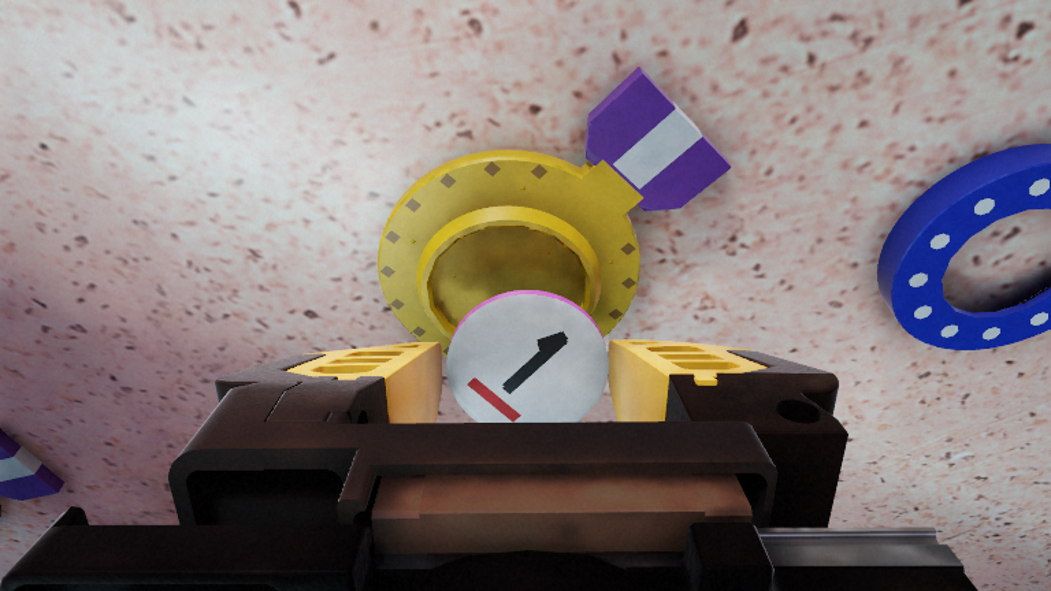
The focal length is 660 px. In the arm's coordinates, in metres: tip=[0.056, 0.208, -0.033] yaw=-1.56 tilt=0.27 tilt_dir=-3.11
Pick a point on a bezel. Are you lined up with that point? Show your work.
Bezel: at (994, 177)
Spot straight below the gripper: (527, 306)
Error right in the image ~ 0.112 m
Error up in the image ~ 0.040 m
Image right, in the arm's axes = (cos(yaw), sin(yaw)) = (cos(-1.56), sin(-1.56)) = (0.011, -1.000)
Image up, in the arm's axes = (-sin(yaw), cos(yaw)) = (1.000, 0.011)
Move = error right * image right + error up * image up = 0.112 * (0.011, -1.000) + 0.040 * (1.000, 0.011) = (0.041, -0.112) m
New position = tip + move = (0.056, 0.208) + (0.041, -0.112) = (0.097, 0.096) m
Length of the move = sqrt(0.041**2 + (-0.112)**2) = 0.119 m
Lined up (within 0.02 m)? 0.119 >= 0.02, so no
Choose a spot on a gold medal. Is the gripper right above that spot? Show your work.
Gold medal: at (478, 214)
Spot straight below the gripper: (527, 306)
Error right in the image ~ -0.012 m
Error up in the image ~ 0.030 m
Image right, in the arm's axes = (cos(yaw), sin(yaw)) = (cos(-1.56), sin(-1.56)) = (0.011, -1.000)
Image up, in the arm's axes = (-sin(yaw), cos(yaw)) = (1.000, 0.011)
Move = error right * image right + error up * image up = -0.012 * (0.011, -1.000) + 0.030 * (1.000, 0.011) = (0.030, 0.012) m
New position = tip + move = (0.056, 0.208) + (0.030, 0.012) = (0.086, 0.220) m
Length of the move = sqrt(0.030**2 + 0.012**2) = 0.032 m
Lined up (within 0.02 m)? 0.032 >= 0.02, so no
